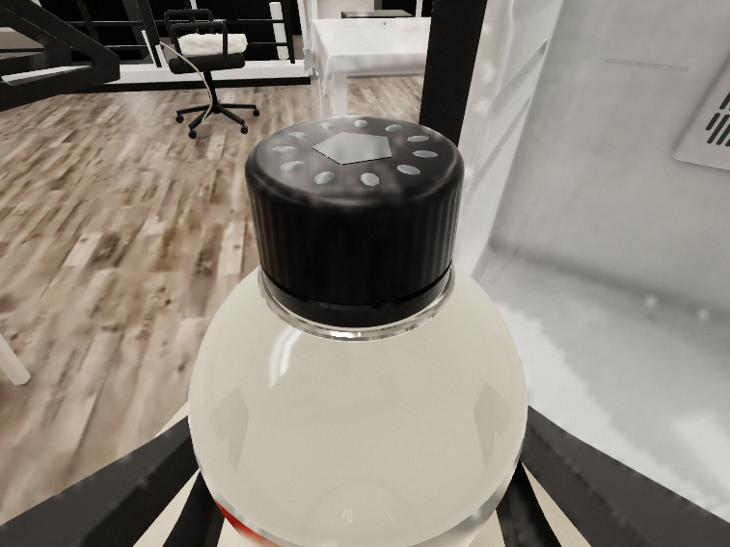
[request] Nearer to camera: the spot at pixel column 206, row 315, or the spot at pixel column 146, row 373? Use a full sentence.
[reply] Of the spot at pixel column 206, row 315 and the spot at pixel column 146, row 373, the lower depth value goes to the spot at pixel column 146, row 373.
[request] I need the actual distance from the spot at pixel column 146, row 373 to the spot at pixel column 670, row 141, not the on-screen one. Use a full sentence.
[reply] The actual distance between the spot at pixel column 146, row 373 and the spot at pixel column 670, row 141 is close to 138.0 centimeters.
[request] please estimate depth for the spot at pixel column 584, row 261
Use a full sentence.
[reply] The distance from the camera to the spot at pixel column 584, row 261 is 39.7 centimeters.
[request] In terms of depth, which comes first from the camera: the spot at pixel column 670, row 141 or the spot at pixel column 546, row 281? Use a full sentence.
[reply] Comparing the spot at pixel column 670, row 141 with the spot at pixel column 546, row 281, the nearer to the camera is the spot at pixel column 670, row 141.
